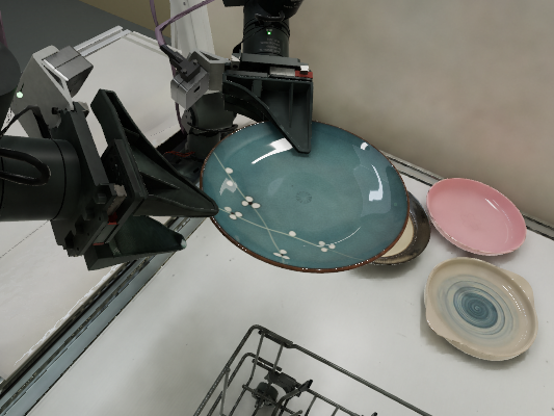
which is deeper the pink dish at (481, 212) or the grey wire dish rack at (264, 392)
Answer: The pink dish.
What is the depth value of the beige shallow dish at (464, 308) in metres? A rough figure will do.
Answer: 0.77 metres.
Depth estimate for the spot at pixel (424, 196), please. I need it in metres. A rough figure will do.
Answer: 0.97 metres.
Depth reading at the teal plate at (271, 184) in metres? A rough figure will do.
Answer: 0.50 metres.
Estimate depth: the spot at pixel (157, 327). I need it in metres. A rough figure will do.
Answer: 0.69 metres.
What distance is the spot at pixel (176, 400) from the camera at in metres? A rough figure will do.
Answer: 0.62 metres.
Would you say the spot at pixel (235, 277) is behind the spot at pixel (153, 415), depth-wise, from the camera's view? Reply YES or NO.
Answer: YES.
